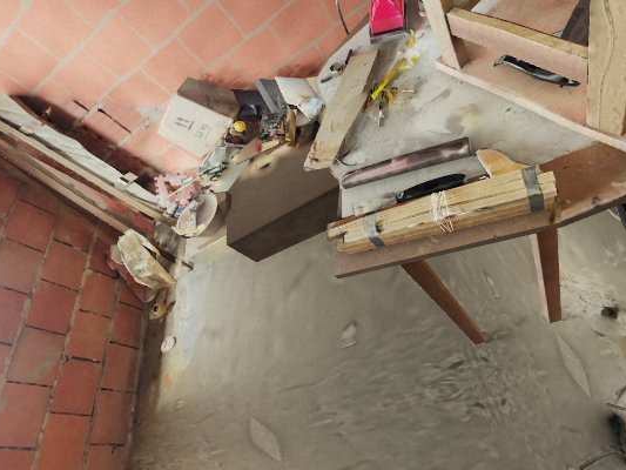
Tell me the distance from the viewpoint to the white bowl seen at x=197, y=214. Answer in millimeters. Digits only. -> 2098
Is the wooden board seen at x=338, y=121 less than 460 mm away from where the picture was taken? (yes/no) -> No
I want to know how far the spot at pixel x=175, y=183 is from the wooden board seen at x=338, y=121. Answer in millimeters. Digits only. -> 1696
Let me know whether the dark brownish-purple bar seen at x=396, y=166 is farther from the camera than 1000 mm. (yes/no) -> No
